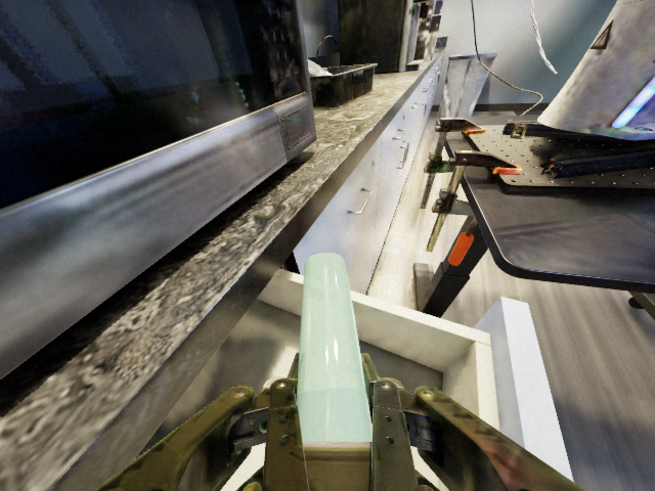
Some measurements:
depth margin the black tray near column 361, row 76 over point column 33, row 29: 57.5cm
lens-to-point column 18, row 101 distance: 9.8cm
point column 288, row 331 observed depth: 30.5cm
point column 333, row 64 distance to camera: 133.5cm
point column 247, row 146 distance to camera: 22.1cm
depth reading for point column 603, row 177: 31.2cm
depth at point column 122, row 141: 13.5cm
